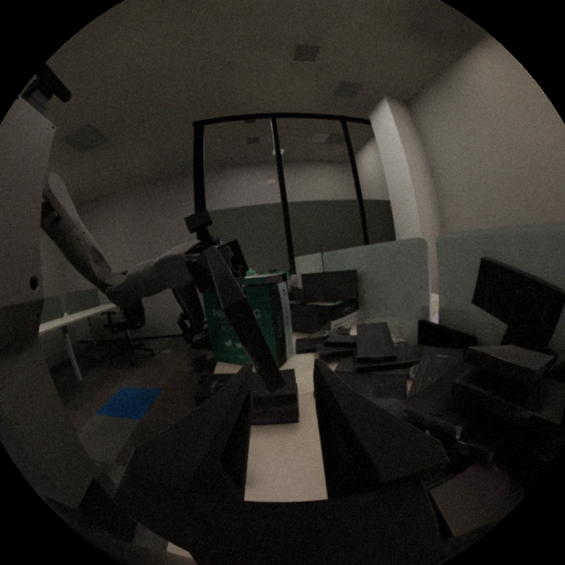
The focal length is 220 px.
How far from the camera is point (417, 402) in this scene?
0.721 ft

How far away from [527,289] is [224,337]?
0.72m

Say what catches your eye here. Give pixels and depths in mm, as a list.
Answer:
- flat dark box (500, 363): 137 mm

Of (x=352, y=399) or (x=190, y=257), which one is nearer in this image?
(x=352, y=399)

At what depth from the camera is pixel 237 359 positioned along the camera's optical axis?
0.62 meters

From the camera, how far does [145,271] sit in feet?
1.71

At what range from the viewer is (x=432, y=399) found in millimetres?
215

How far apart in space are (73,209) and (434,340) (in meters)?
1.06

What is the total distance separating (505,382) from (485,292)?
218 millimetres

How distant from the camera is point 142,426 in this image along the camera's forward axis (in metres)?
1.14

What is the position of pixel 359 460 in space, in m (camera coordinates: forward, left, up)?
(0.040, -0.019, -0.044)

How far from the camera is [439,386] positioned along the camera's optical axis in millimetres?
240

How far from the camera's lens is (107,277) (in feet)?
1.94

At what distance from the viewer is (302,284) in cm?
82.6

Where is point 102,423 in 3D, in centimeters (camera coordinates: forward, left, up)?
(106.9, 138.2, -108.3)

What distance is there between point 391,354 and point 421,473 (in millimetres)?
489

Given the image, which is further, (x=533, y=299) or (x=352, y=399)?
(x=533, y=299)

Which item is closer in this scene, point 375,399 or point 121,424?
point 375,399
